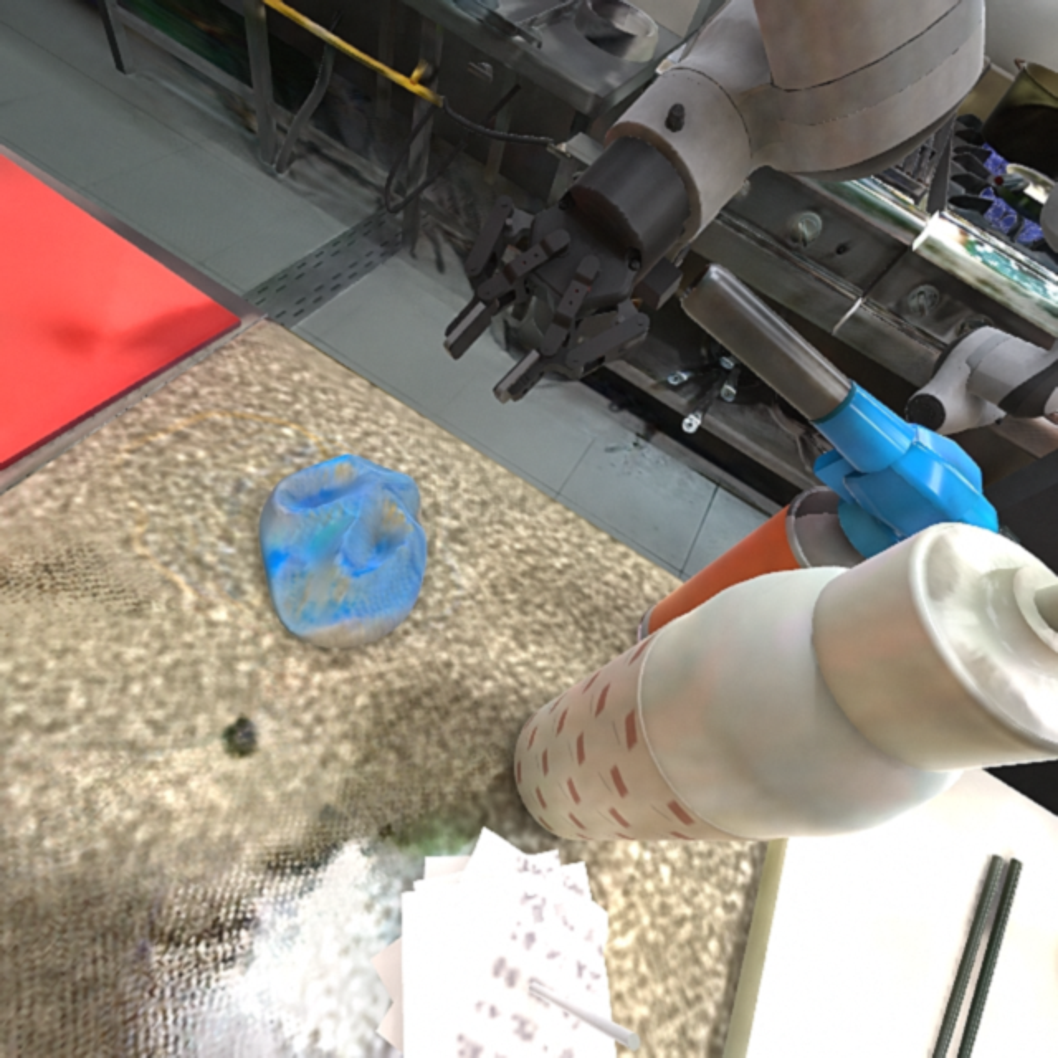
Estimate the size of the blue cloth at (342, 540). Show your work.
Physical size ≈ 12.2 cm
Edges: (329, 459), (360, 644)
Size in the image = √((360 − 329)² + (644 − 459)²) = 188 px
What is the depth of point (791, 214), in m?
1.144
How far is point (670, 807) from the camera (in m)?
0.182
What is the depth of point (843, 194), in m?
1.063
